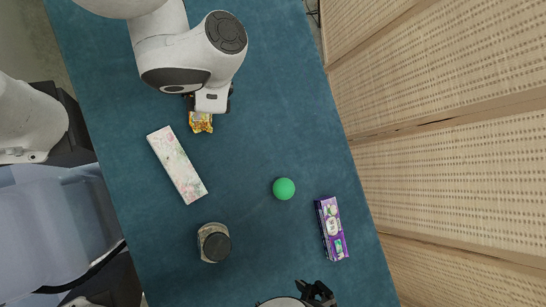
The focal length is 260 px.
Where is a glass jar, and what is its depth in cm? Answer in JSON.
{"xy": [217, 226], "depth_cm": 64.6}
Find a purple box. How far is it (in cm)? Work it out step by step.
Location: (332, 238)
Edge pixels: (323, 196), (338, 260)
Span in pixels = √((338 - 323)² + (260 - 196)²) = 66 px
Actual span ≈ 19.0 cm
Distance = focal length × actual span / span in pixels = 260 × 19.0 / 66 = 74.8 cm
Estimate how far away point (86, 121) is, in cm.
63.1
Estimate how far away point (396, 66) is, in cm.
125.1
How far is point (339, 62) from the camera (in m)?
1.63
